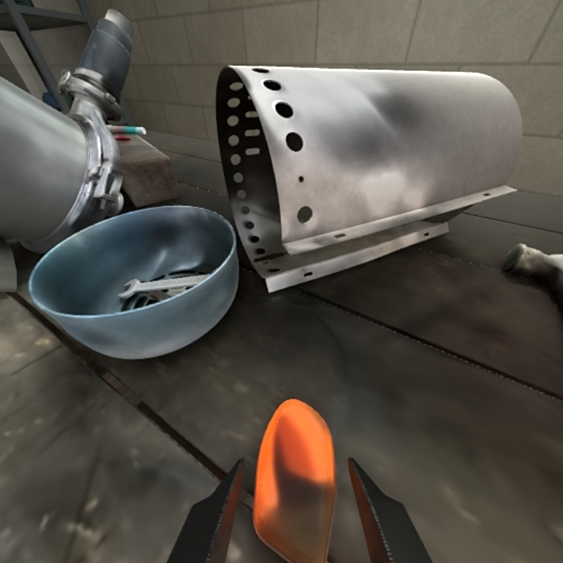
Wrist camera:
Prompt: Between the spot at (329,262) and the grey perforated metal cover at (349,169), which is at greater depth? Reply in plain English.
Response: the spot at (329,262)

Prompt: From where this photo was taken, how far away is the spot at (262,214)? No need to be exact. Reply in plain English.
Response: That's 31 cm.

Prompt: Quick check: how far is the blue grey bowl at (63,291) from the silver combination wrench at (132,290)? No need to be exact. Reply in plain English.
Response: Roughly 5 cm.

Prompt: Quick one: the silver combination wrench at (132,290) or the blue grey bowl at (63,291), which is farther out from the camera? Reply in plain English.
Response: I'd go with the silver combination wrench.

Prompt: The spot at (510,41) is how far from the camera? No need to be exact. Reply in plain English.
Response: Estimated at 68 cm.

